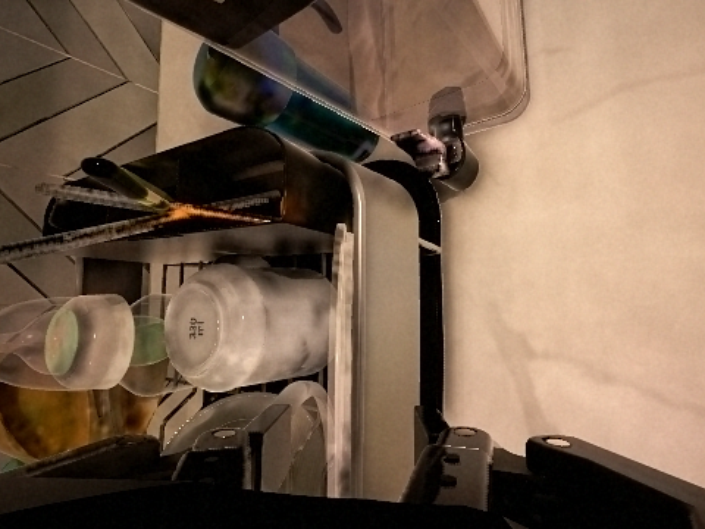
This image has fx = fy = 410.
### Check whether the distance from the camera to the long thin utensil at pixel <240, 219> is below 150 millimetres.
Nope

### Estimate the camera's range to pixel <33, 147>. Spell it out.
Four hundred eighty-five millimetres

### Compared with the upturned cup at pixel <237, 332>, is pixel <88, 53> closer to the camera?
Nope

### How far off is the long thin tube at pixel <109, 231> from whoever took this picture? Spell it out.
Two hundred sixteen millimetres

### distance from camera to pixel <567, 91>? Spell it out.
Two hundred seventy-three millimetres

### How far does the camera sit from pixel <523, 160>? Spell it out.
Two hundred eighty-seven millimetres

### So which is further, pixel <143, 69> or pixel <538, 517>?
Pixel <143, 69>

